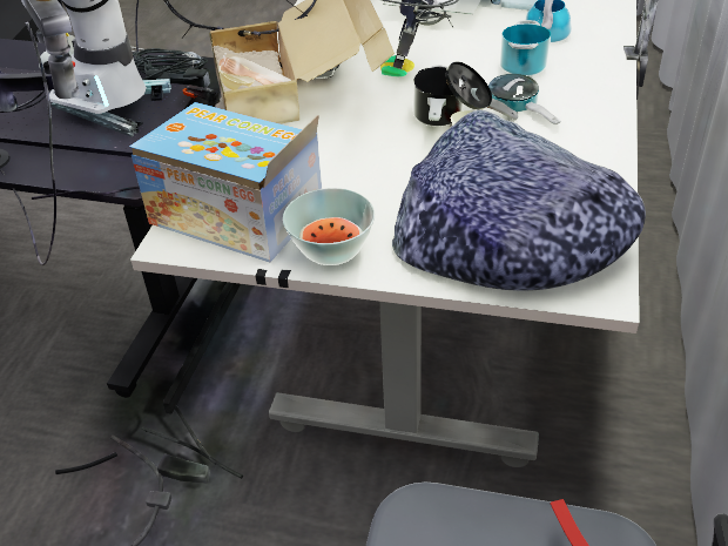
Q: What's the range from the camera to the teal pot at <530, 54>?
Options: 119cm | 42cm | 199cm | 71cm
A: 199cm
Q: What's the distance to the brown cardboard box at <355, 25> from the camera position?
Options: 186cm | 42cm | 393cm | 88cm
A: 186cm
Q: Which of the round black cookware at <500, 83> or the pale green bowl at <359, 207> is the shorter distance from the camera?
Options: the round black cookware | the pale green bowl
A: the pale green bowl
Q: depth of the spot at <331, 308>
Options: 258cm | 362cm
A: 258cm
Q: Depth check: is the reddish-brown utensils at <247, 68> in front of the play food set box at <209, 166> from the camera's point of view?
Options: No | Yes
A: No
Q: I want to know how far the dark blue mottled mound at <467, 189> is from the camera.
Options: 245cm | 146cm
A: 146cm
